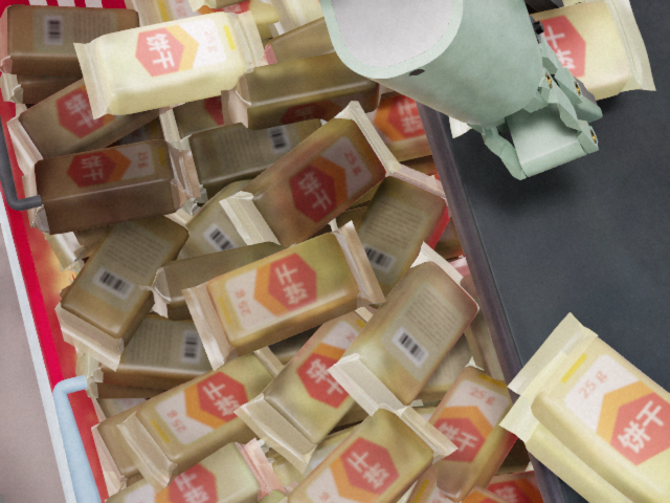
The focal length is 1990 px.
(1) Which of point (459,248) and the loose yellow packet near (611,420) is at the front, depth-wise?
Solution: loose yellow packet near (611,420)
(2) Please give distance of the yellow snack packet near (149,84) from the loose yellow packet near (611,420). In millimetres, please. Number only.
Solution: 326
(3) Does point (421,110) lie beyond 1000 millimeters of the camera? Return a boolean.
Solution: false
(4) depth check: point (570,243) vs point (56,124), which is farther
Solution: point (56,124)
